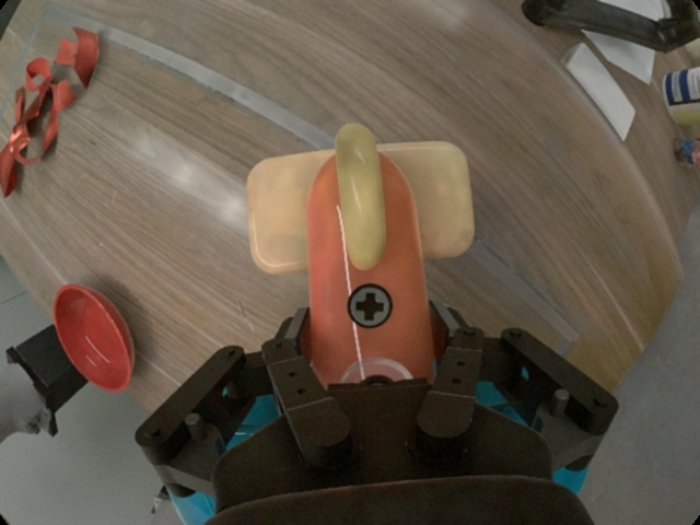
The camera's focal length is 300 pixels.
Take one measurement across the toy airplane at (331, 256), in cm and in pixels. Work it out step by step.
Real size ~ 10.6 cm
Edge pixels: (254, 262), (468, 248)
Apparent size = sqrt((468 - 254)**2 + (262 - 248)**2) = 214 px
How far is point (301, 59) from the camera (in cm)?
24.4
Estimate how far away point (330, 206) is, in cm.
11.3
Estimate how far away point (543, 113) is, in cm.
25.3
